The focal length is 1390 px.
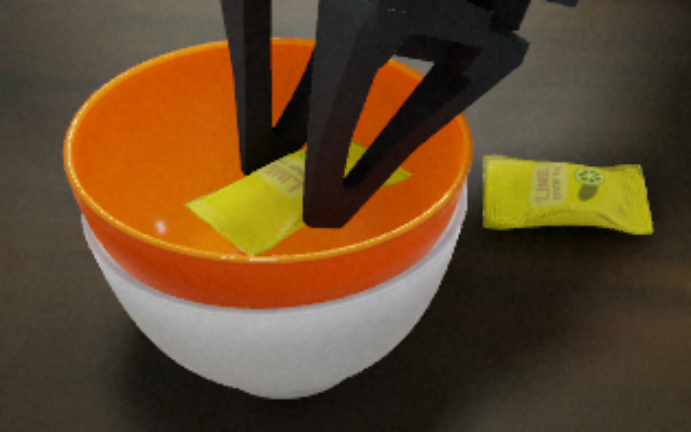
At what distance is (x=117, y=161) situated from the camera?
0.43 meters

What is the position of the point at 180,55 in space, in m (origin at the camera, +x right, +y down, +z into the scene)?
(-0.052, -0.051, 0.445)

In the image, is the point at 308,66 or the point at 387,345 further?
the point at 308,66

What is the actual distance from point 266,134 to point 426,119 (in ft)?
0.18

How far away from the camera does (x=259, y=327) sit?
14.78 inches

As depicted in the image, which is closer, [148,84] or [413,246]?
[413,246]

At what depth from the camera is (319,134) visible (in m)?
0.39

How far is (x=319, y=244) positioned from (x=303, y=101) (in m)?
0.05

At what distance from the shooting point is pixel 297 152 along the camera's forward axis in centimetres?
43.5

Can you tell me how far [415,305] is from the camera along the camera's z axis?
39.9 centimetres

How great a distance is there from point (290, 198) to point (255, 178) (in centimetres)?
1.5

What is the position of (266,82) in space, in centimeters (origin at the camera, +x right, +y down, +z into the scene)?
(-2.4, -4.0, 42.0)

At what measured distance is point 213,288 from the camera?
1.210 feet

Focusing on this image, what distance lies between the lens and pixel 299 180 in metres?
0.42

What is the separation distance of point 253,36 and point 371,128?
6.1 centimetres

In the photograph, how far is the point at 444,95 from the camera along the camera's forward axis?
40.2 centimetres

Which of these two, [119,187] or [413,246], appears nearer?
[413,246]
